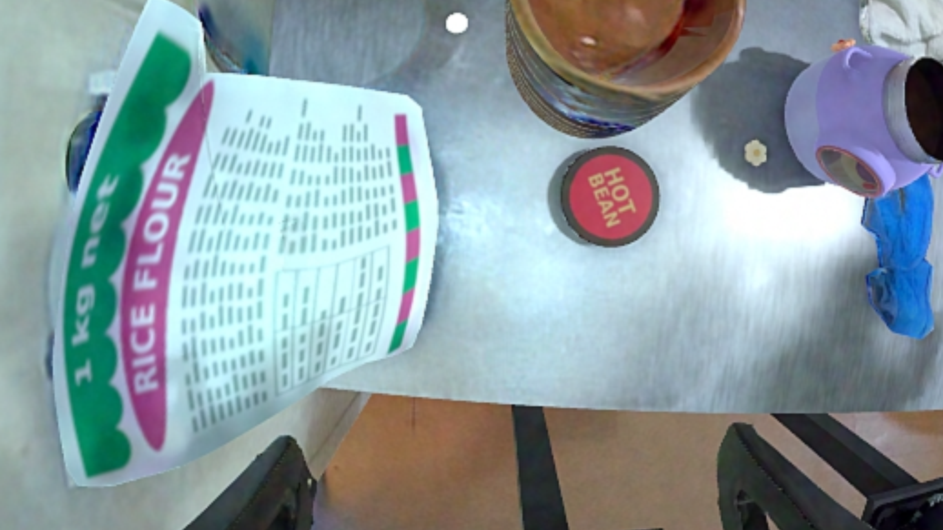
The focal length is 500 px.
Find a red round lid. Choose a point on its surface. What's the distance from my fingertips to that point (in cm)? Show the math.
Where the fingertips would meet: at (513, 455), depth: about 10.1 cm
Red round lid: at (598, 186), depth: about 33.4 cm
Ahead = object depth - fingertip depth = 33.4 - 10.1 = 23.3 cm
Right of the fingertips: about 5.5 cm
Down from the fingertips: about -11.9 cm
Straight-line distance = sqrt(ahead^2 + right^2 + down^2) = sqrt(23.3^2 + 5.5^2 + (-11.9)^2) = 26.7 cm
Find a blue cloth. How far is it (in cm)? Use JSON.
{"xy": [903, 239], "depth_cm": 35.3}
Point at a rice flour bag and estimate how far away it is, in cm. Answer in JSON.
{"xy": [266, 288], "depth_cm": 20.8}
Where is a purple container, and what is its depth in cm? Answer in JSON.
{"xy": [851, 133], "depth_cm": 25.5}
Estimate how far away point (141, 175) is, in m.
0.141
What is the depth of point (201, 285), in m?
0.181
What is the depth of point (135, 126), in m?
0.128
